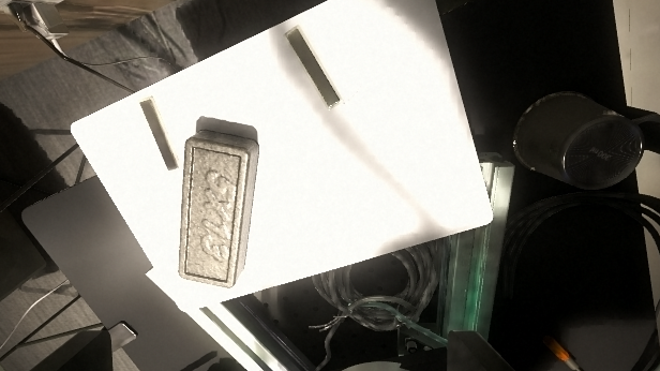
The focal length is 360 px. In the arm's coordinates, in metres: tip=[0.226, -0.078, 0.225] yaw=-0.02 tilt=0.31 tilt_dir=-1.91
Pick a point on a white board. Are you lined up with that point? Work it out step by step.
White board: at (325, 184)
Spot straight below the gripper: (326, 145)
Gap right in the picture ≈ 0.000 m
Gap up in the picture ≈ -0.033 m
Picture right, in the arm's axes = (cos(yaw), sin(yaw)) = (cos(-0.02), sin(-0.02)) = (1.000, -0.020)
Picture up, in the arm's axes = (-sin(yaw), cos(yaw)) = (0.020, 1.000)
Move = gap right × picture right + gap up × picture up = 0.000 × (1.000, -0.020) + (-0.033) × (0.020, 1.000) = (-0.001, -0.033) m
Goal = tip + move = (0.226, -0.078) + (-0.001, -0.033) = (0.225, -0.111) m
Distance to move = √((-0.001)² + (-0.033)²) = 0.033 m
Lined up (within 0.02 m)? 0.033 ≥ 0.02, so no
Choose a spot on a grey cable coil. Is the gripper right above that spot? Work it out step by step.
Grey cable coil: at (371, 320)
Spot straight below the gripper: (326, 145)
Gap right in the picture ≈ 0.050 m
Gap up in the picture ≈ -0.198 m
Picture right, in the arm's axes = (cos(yaw), sin(yaw)) = (cos(-0.02), sin(-0.02)) = (1.000, -0.020)
Picture up, in the arm's axes = (-sin(yaw), cos(yaw)) = (0.020, 1.000)
Move = gap right × picture right + gap up × picture up = 0.050 × (1.000, -0.020) + (-0.198) × (0.020, 1.000) = (0.046, -0.199) m
Goal = tip + move = (0.226, -0.078) + (0.046, -0.199) = (0.272, -0.277) m
Distance to move = √(0.046² + (-0.199)²) = 0.204 m
Lined up (within 0.02 m)? 0.204 ≥ 0.02, so no
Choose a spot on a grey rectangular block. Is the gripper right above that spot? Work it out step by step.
Grey rectangular block: at (219, 241)
Spot straight below the gripper: (326, 145)
Gap right in the picture ≈ -0.084 m
Gap up in the picture ≈ -0.077 m
Picture right, in the arm's axes = (cos(yaw), sin(yaw)) = (cos(-0.02), sin(-0.02)) = (1.000, -0.020)
Picture up, in the arm's axes = (-sin(yaw), cos(yaw)) = (0.020, 1.000)
Move = gap right × picture right + gap up × picture up = -0.084 × (1.000, -0.020) + (-0.077) × (0.020, 1.000) = (-0.086, -0.075) m
Goal = tip + move = (0.226, -0.078) + (-0.086, -0.075) = (0.140, -0.153) m
Distance to move = √((-0.086)² + (-0.075)²) = 0.114 m
Lined up (within 0.02 m)? 0.114 ≥ 0.02, so no
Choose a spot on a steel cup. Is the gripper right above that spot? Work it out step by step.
Steel cup: at (583, 151)
Spot straight below the gripper: (326, 145)
Gap right in the picture ≈ 0.186 m
Gap up in the picture ≈ 0.002 m
Picture right, in the arm's axes = (cos(yaw), sin(yaw)) = (cos(-0.02), sin(-0.02)) = (1.000, -0.020)
Picture up, in the arm's axes = (-sin(yaw), cos(yaw)) = (0.020, 1.000)
Move = gap right × picture right + gap up × picture up = 0.186 × (1.000, -0.020) + 0.002 × (0.020, 1.000) = (0.186, -0.002) m
Goal = tip + move = (0.226, -0.078) + (0.186, -0.002) = (0.412, -0.080) m
Distance to move = √(0.186² + (-0.002)²) = 0.186 m
Lined up (within 0.02 m)? 0.186 ≥ 0.02, so no
